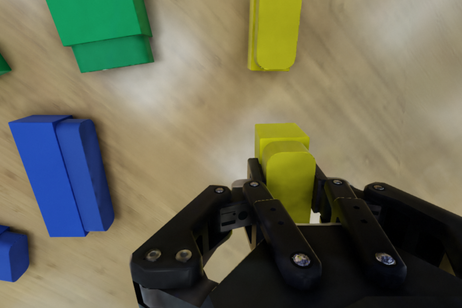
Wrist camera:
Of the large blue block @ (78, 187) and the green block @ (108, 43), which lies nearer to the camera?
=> the green block
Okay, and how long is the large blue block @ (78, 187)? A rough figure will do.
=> 13 cm
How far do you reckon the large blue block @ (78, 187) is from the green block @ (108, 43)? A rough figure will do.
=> 14 cm
